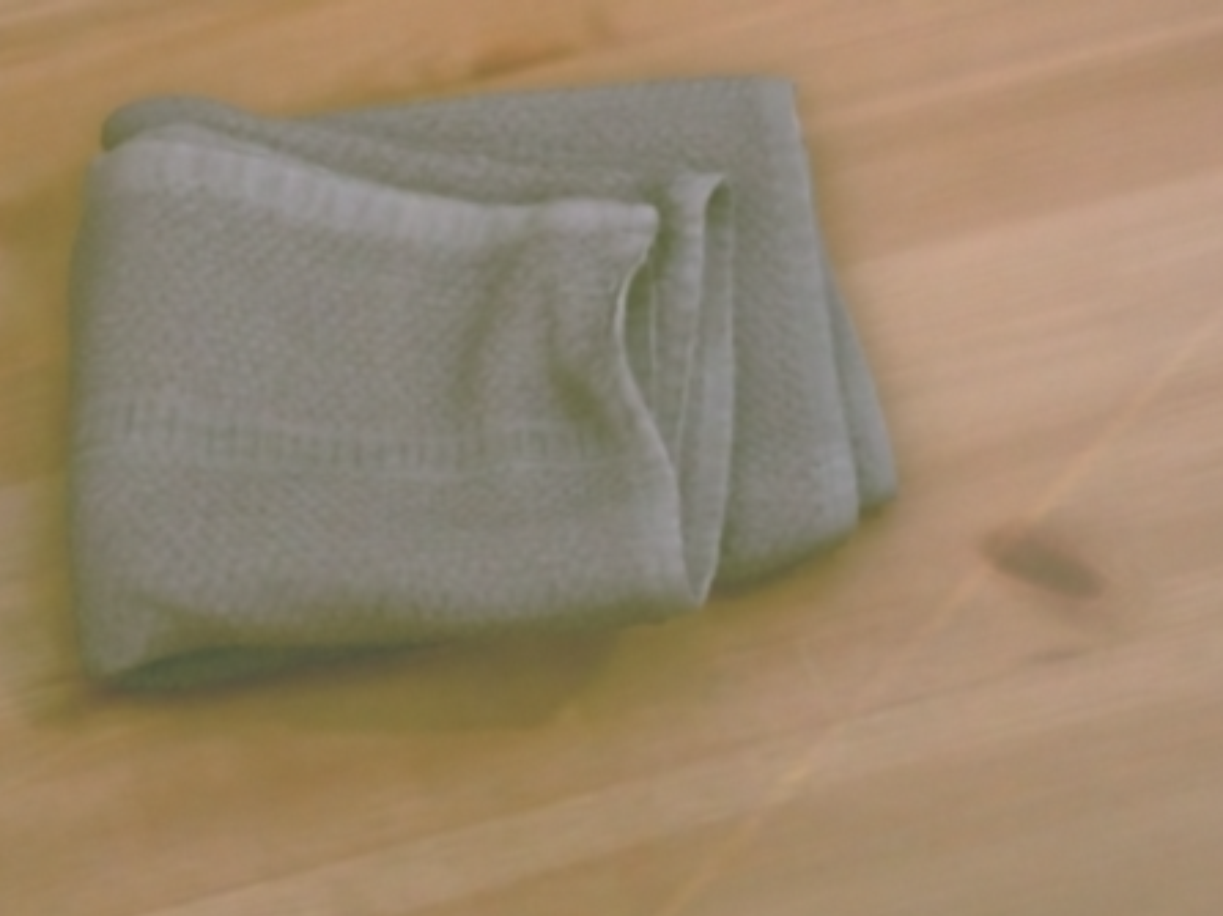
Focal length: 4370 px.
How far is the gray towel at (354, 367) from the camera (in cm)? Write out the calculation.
True span ≈ 22.5 cm
Opposite edges: (69, 406), (844, 300)
Span in pixels = √((844 - 69)² + (406 - 300)²) = 782 px
Depth = focal length · true span / span in pixels = 4370 · 22.5 / 782 = 125.7 cm
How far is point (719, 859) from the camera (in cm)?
118.8
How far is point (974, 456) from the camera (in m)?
1.24
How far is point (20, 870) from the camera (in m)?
1.19
